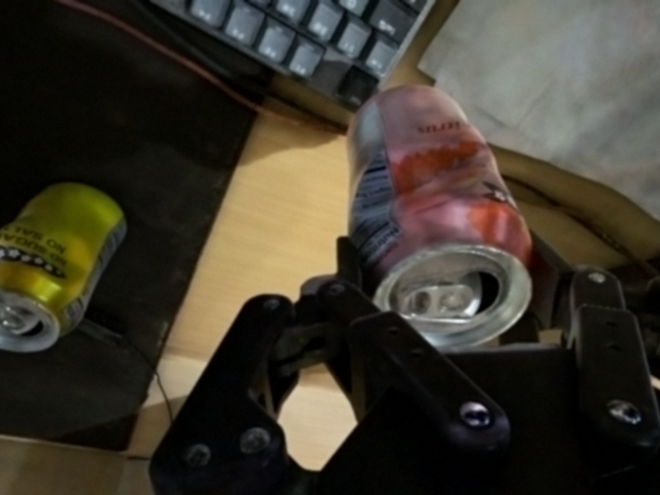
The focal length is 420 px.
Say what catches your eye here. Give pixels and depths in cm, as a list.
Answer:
- red cable (140,36): 26.4 cm
- yellow can (32,293): 25.3 cm

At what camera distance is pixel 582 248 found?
39.4 centimetres

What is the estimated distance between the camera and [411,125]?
0.181 meters

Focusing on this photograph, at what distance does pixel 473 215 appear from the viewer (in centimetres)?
12.9

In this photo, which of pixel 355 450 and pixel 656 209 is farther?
pixel 656 209

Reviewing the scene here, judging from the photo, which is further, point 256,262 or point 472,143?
point 256,262

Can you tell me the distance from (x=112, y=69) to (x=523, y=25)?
0.879ft

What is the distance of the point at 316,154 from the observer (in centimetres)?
32.6

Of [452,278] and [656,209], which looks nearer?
[452,278]

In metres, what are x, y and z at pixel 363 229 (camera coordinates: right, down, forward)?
(0.012, -0.006, 0.148)

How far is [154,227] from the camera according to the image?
0.364 m

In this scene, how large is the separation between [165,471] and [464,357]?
64mm

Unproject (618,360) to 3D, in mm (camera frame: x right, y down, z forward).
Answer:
(57, 22, 81)

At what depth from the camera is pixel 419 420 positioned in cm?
8.0

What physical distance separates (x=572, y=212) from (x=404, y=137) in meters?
0.252

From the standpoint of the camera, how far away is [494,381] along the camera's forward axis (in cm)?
8.7

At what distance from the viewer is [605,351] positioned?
8.4cm

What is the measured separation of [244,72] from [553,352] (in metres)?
0.258
